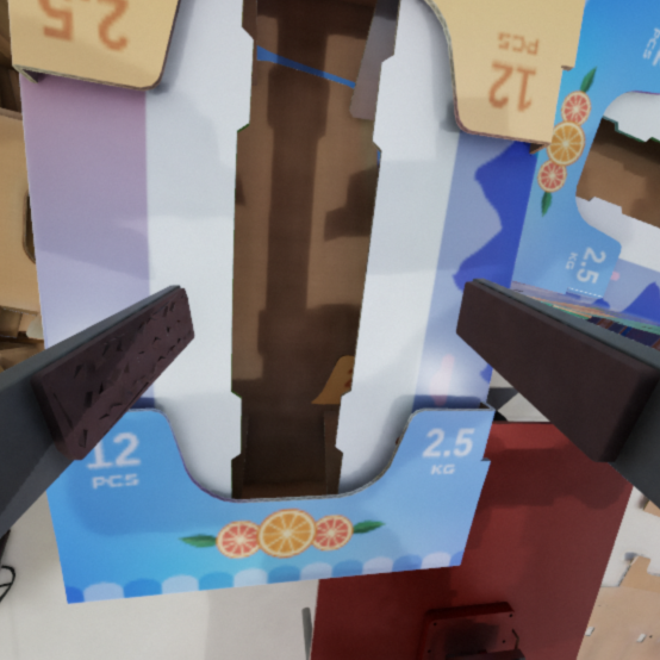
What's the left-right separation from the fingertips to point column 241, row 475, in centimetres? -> 6.0cm left.
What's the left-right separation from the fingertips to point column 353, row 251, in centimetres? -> 2.8cm right.
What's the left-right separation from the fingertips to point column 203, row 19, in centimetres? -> 5.3cm left.
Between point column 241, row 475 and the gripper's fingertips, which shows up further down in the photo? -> Point column 241, row 475.
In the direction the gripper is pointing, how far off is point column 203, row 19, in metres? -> 0.068m.
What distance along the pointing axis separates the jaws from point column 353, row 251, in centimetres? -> 14.8cm.
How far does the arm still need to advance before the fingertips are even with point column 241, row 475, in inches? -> 2.3in.
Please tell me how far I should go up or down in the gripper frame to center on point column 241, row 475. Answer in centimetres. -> 16.1cm down.
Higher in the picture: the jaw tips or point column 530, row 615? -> The jaw tips.
